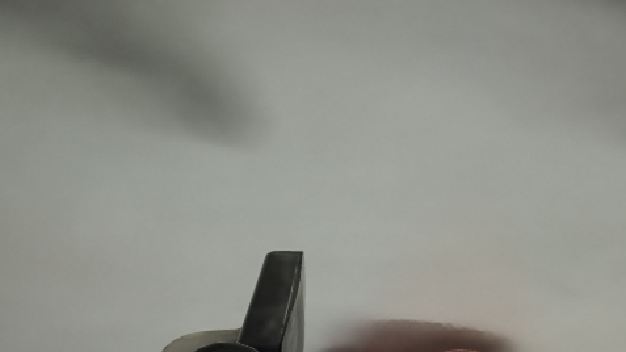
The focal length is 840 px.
Query: Please give the horizontal and the vertical move that line up the jaws with the spot at pixel <51, 325>. No need to be exact.
Result: left by 5 in; down by 2 in
Query: Identify whether the end effector should move up or down in the wrist image to point at the spot at pixel <406, 294>.
Result: down
Query: Does the spot at pixel <406, 294> appear on the left or right relative to the tool tip?
Result: left
